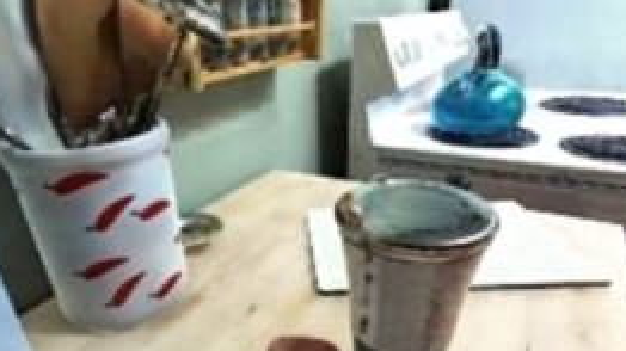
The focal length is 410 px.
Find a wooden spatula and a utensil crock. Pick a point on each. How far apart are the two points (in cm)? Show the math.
Wooden spatula: pixel (89, 32), depth ≈ 35.6 cm
Utensil crock: pixel (125, 185), depth ≈ 34.1 cm
Difference across the image ≈ 13.8 cm
Depth difference = 35.6 - 34.1 = 1.5 cm
Straight-line distance = sqrt(difference across the image^2 + depth difference^2) = sqrt(13.8^2 + 1.5^2) = 13.9 cm
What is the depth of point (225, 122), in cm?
65.6
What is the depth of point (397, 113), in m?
1.052
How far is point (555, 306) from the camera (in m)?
0.397
